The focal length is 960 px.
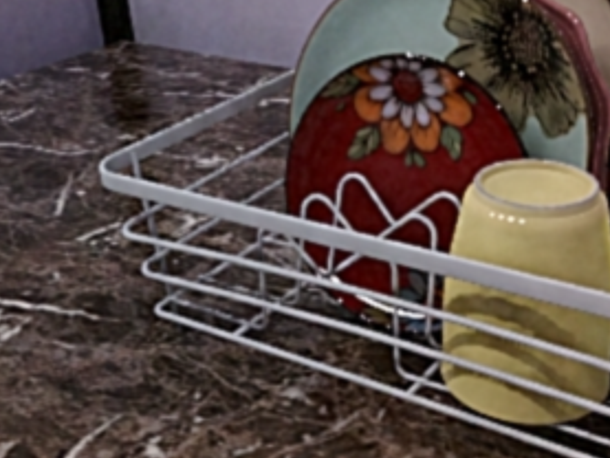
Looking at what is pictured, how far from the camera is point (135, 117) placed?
3.139ft

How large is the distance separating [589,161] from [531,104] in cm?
4.9

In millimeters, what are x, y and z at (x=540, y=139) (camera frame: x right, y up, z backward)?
(130, 49, -525)

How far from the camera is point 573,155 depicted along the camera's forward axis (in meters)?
0.51

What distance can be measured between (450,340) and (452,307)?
0.72 inches

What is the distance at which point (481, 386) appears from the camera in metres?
0.44

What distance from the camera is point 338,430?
0.49 metres

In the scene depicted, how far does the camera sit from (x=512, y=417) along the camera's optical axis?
17.18 inches

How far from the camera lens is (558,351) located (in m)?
0.39

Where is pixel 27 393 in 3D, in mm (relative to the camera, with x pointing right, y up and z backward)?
(-154, -91, -545)

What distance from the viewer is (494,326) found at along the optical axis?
0.41m

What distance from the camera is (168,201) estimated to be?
49.2 cm

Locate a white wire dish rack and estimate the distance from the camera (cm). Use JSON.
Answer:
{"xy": [531, 287], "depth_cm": 38.2}

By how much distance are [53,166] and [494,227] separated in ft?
1.77
